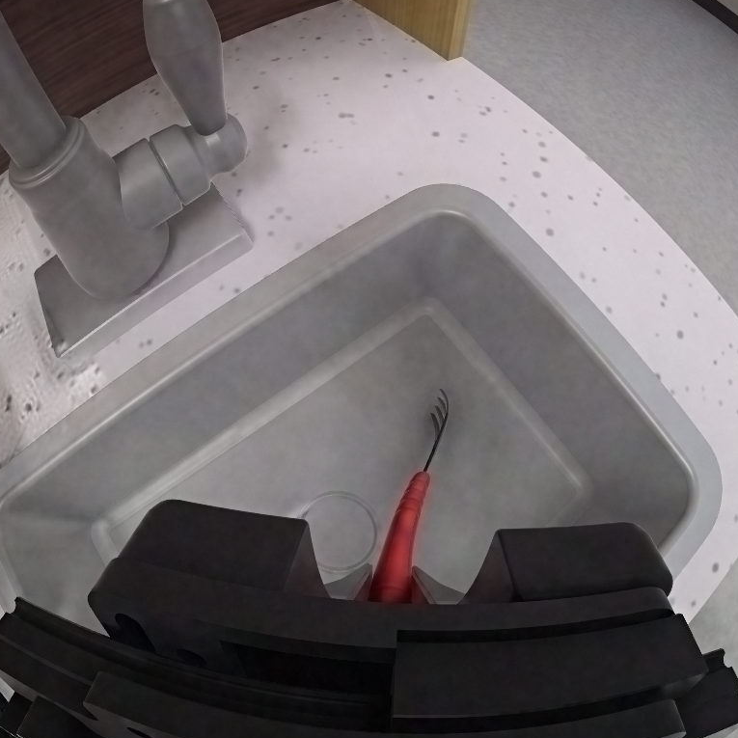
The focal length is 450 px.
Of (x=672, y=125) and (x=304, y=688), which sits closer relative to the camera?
(x=304, y=688)

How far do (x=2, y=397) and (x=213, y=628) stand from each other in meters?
0.185

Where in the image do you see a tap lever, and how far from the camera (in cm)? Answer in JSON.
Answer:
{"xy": [180, 10], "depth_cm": 8.1}

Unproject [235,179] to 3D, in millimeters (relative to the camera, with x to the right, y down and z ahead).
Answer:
(-60, -82, 179)

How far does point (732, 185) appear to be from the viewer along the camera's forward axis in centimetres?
94.6

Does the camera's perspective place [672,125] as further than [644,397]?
Yes

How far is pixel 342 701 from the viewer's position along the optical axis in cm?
3.4

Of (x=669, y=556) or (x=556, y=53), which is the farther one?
(x=556, y=53)

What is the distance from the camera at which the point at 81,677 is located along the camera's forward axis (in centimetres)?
3.1

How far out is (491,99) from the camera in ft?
0.645

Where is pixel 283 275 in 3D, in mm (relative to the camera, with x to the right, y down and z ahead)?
(-32, -35, 162)

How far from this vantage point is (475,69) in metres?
0.205

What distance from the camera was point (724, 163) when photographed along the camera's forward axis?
0.973m

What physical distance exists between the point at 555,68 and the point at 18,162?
57.68 inches

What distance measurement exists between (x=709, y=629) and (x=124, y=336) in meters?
1.061

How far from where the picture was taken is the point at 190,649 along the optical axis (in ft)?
0.121

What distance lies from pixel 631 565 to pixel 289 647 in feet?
0.117

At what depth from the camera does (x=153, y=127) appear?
0.629 ft
